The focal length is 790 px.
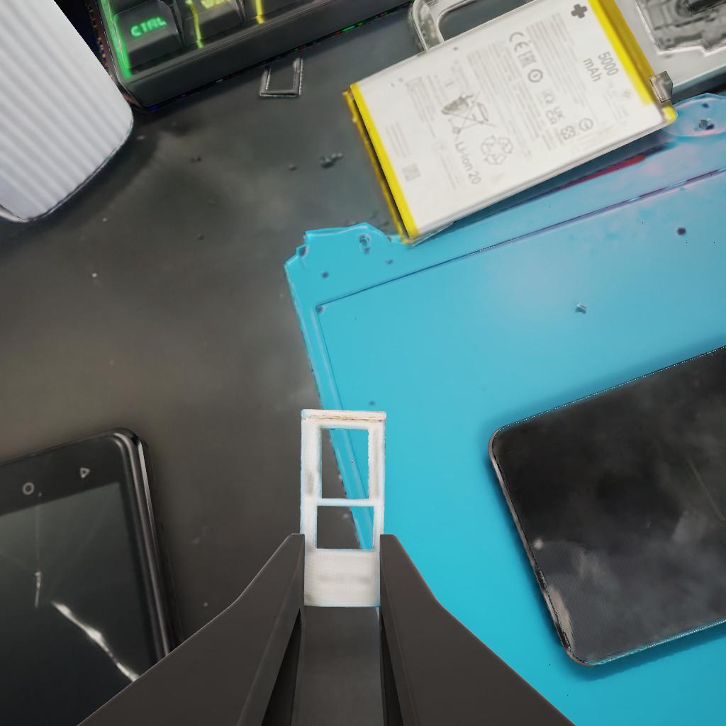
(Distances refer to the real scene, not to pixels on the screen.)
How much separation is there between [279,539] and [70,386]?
98 millimetres

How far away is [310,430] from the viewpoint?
0.516 feet

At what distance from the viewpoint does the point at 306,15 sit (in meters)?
0.293

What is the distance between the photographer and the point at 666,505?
23.6 cm

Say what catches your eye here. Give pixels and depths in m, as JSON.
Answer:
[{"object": "black phone", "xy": [514, 516], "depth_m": 0.244}, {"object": "white sim tray", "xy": [344, 571], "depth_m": 0.152}, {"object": "white phone battery", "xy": [532, 62], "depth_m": 0.279}]

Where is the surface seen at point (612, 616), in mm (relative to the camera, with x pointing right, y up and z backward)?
(73, -74, -231)

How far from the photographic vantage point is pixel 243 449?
0.904 ft

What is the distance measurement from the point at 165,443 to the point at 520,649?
0.138m

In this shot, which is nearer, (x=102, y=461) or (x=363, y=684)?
(x=363, y=684)

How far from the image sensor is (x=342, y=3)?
29.3 centimetres

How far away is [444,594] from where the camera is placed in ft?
0.827

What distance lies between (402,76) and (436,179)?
4.4 centimetres

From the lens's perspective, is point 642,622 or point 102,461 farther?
point 102,461

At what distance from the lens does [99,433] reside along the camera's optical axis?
0.275m

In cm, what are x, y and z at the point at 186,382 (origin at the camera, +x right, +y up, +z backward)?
(-6.4, -0.7, -28.5)

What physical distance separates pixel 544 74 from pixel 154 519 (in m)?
0.203

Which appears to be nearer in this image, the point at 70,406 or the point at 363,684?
the point at 363,684

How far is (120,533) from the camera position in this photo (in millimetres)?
264
